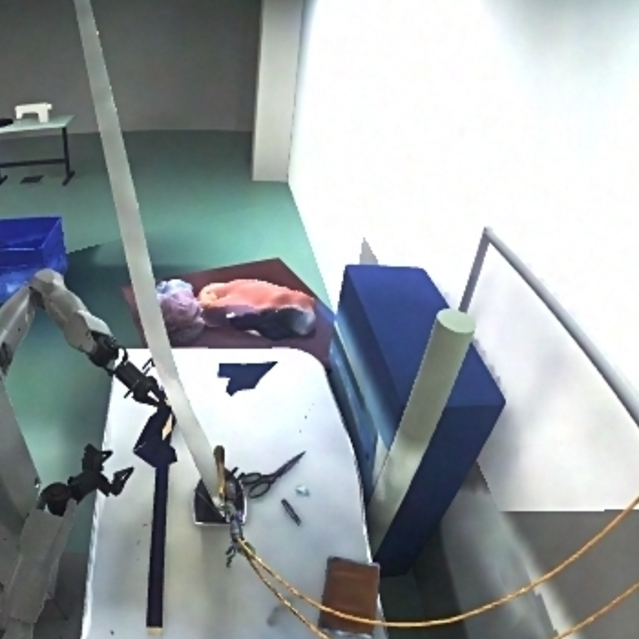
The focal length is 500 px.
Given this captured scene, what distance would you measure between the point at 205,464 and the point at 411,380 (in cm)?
66.4

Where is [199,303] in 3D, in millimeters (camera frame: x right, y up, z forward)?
(-574, 78, 2365)

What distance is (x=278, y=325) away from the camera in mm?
2358

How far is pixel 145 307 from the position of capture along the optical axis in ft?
3.599

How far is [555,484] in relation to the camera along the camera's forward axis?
1.259 meters

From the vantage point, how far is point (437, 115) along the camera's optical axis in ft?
6.683

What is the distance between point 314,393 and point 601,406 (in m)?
1.065

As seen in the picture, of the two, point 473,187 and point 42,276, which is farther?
point 473,187

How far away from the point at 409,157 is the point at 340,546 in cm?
180.8

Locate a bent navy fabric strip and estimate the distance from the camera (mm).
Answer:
(148,453), 1340 mm

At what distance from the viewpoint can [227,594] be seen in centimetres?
117.5

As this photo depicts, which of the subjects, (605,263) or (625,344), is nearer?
(625,344)

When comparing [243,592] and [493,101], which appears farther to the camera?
[493,101]

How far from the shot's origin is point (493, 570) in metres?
1.499

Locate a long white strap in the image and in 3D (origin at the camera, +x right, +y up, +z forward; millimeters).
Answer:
(134, 245), at (-402, 167, 1037)

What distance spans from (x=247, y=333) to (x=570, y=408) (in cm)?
155.6

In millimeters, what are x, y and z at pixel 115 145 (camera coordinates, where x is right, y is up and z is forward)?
(-416, 374, 947)

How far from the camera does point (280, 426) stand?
5.643 ft

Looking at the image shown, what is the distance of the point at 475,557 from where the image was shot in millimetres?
1629
